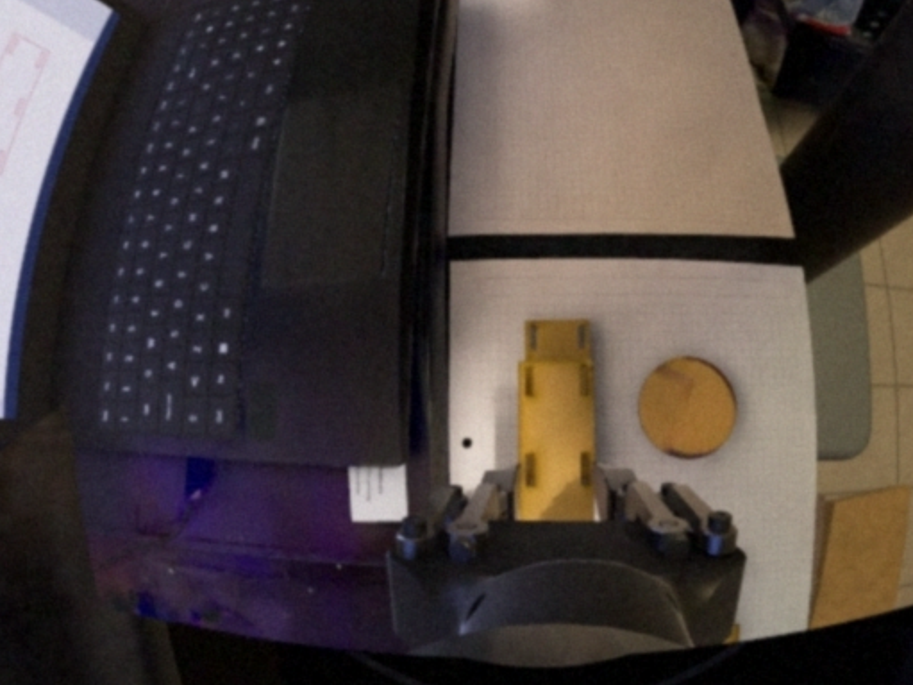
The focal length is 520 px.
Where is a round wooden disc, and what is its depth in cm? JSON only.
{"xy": [674, 403], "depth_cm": 27.1}
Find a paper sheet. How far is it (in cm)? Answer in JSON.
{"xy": [654, 109], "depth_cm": 29.6}
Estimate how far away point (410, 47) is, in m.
0.28
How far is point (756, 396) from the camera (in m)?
0.27
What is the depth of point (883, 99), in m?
0.27
